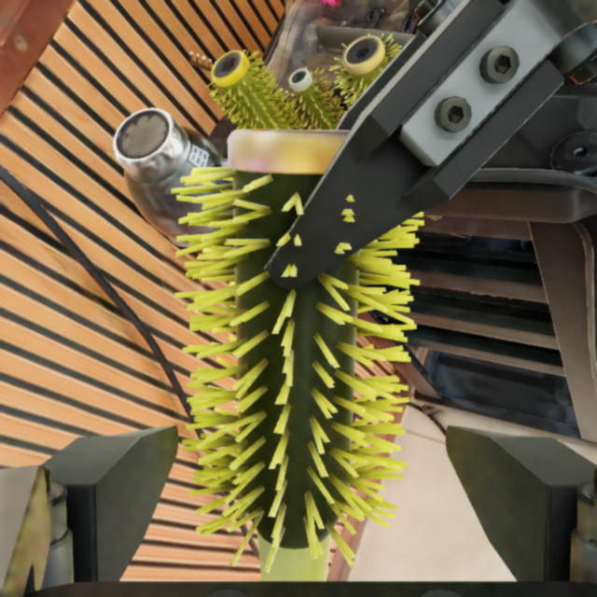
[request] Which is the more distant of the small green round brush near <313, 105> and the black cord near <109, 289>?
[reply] The black cord.
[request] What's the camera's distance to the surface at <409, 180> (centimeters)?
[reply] 10.2 cm.
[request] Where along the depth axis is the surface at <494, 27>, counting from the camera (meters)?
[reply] 0.090 m.
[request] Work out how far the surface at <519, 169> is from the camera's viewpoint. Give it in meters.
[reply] 0.395 m.
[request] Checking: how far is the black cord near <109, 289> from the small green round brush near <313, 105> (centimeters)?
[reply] 25.9 cm.
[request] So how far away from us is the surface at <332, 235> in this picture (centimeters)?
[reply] 10.8 cm.
